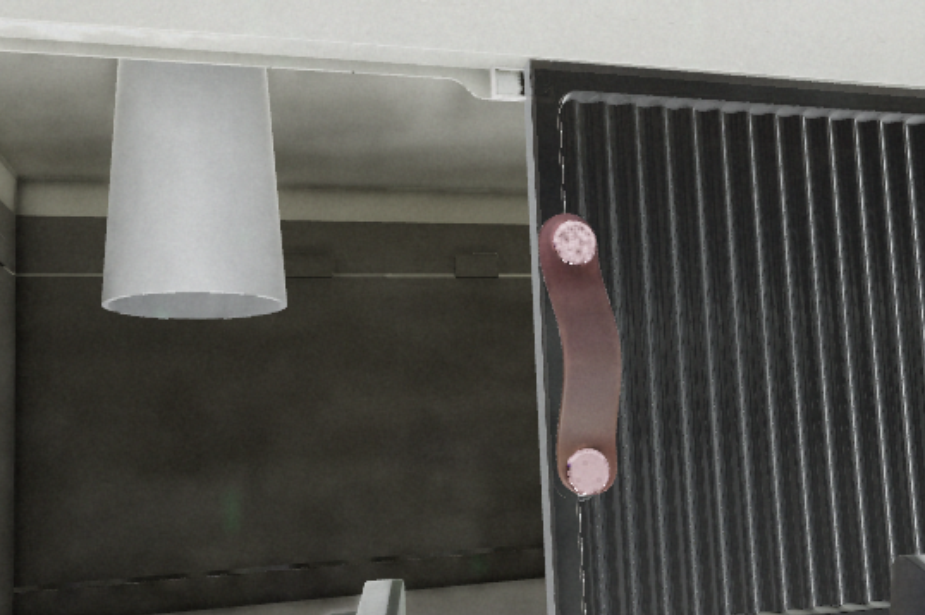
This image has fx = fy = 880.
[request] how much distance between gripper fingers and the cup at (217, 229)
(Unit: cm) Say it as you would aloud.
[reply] twenty centimetres
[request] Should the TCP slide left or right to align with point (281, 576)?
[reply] left
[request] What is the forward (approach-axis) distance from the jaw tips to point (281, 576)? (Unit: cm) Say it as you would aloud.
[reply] thirty-five centimetres
